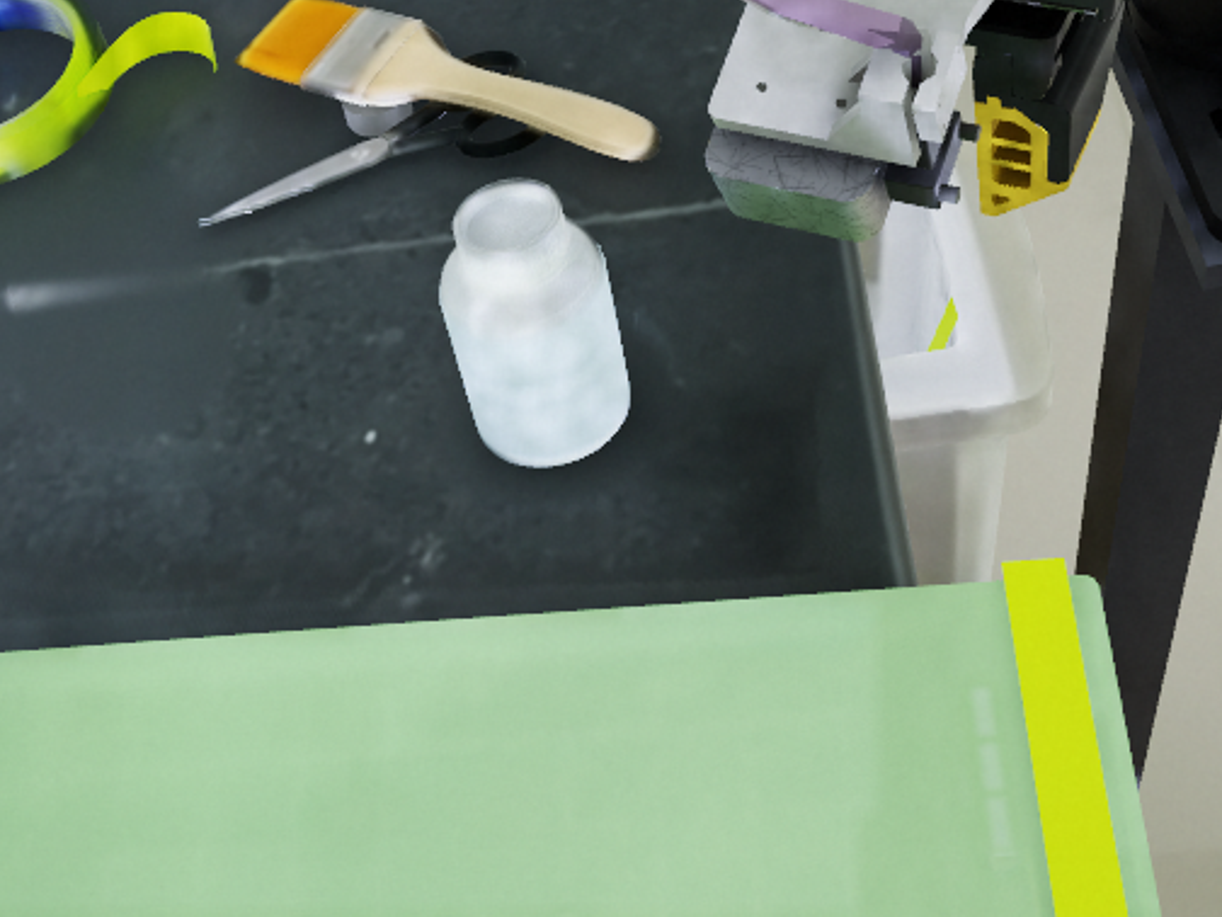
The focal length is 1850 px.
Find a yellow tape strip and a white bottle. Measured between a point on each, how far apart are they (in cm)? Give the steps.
Yellow tape strip: at (1058, 687), depth ≈ 51.7 cm
White bottle: at (524, 314), depth ≈ 53.5 cm
Difference across the image ≈ 18.3 cm
Depth difference = 53.5 - 51.7 = 1.8 cm
Straight-line distance = sqrt(difference across the image^2 + depth difference^2) = sqrt(18.3^2 + 1.8^2) = 18.4 cm
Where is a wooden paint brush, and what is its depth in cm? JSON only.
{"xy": [398, 73], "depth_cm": 67.7}
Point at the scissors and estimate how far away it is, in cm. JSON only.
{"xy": [304, 183], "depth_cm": 66.7}
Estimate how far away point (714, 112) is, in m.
0.435
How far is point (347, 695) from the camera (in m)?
0.542
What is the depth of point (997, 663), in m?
0.525
